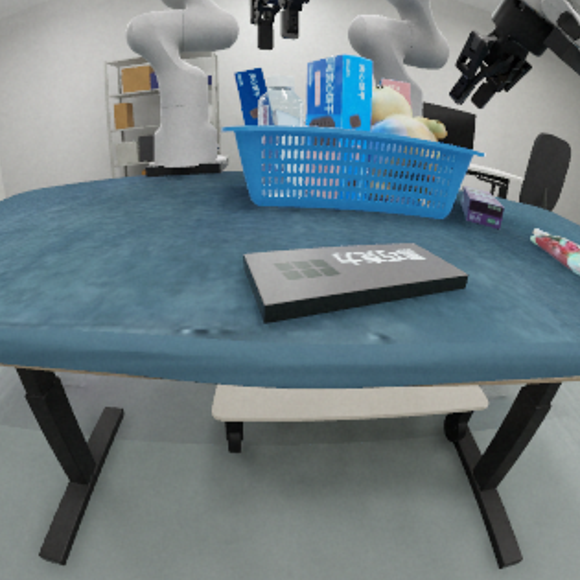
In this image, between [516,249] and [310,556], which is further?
[310,556]

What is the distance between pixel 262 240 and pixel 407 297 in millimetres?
150

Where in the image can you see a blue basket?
[255,135]

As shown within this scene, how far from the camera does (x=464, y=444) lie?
3.212ft

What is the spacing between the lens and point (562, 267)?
35.5 cm

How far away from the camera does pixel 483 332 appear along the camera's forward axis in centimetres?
20.2

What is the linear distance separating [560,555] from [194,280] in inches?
46.45

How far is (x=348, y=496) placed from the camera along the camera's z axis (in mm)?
842

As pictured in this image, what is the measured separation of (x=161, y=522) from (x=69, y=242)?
747 mm

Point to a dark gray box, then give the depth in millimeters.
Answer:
(315,271), 233 millimeters

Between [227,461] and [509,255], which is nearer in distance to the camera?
[509,255]

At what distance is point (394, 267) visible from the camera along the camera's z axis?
0.250 meters

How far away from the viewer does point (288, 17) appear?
13.53 inches

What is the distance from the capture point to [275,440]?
100.9 cm

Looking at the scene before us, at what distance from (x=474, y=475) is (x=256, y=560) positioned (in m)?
0.665

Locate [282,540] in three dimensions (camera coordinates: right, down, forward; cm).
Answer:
(0.0, 59.6, 71.2)

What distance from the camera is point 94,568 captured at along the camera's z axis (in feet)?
1.834

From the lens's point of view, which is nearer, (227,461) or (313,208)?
(313,208)

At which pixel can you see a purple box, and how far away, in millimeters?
(477,212), 480 millimeters

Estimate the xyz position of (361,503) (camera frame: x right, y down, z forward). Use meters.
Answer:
(0.208, 0.556, 0.821)
